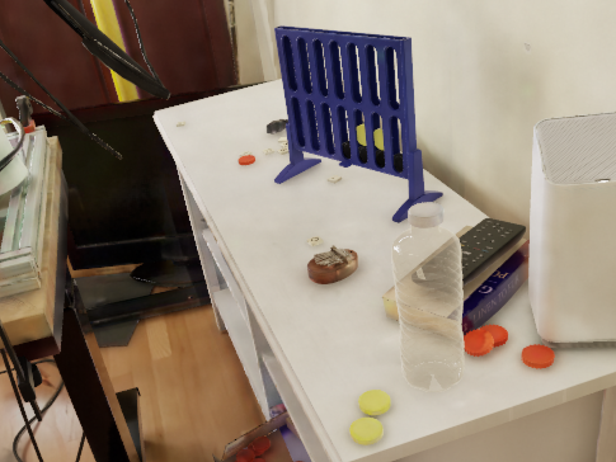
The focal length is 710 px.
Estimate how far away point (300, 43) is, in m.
1.088
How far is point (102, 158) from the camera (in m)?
2.067
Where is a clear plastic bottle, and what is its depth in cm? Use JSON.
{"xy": [440, 326], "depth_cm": 67.1}
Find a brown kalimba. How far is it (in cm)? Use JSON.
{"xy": [342, 264], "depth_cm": 92.7}
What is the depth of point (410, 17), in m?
1.197
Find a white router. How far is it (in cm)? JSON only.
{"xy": [603, 154], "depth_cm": 66.1}
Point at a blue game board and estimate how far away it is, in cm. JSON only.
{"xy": [295, 48], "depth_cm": 108.4}
